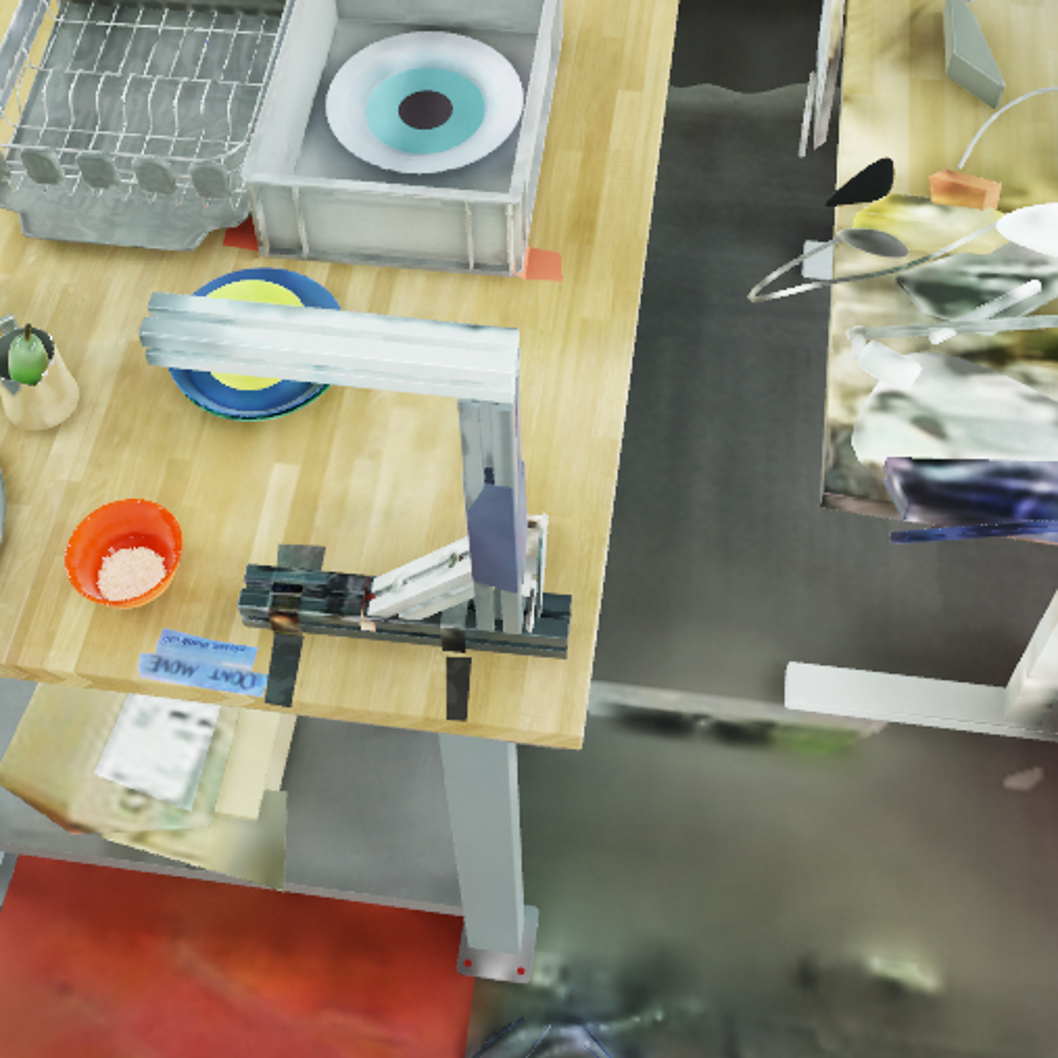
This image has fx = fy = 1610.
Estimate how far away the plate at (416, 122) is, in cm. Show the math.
Real size ≈ 22.9 cm
Edge pixels: (326, 102), (523, 102)
Size in pixels = 523 - 326 = 197 px
Depth = focal length * real size / size in pixels = 1610 * 22.9 / 197 = 187.2 cm
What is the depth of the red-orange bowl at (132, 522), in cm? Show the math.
Real size ≈ 10.8 cm
Edge pixels: (68, 538), (177, 566)
Size in pixels = sqrt((177 - 68)^2 + (566 - 538)^2) = 113 px
Depth = focal length * real size / size in pixels = 1610 * 10.8 / 113 = 153.9 cm
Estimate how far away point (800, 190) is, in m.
2.81
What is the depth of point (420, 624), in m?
1.45
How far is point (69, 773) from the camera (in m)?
1.91
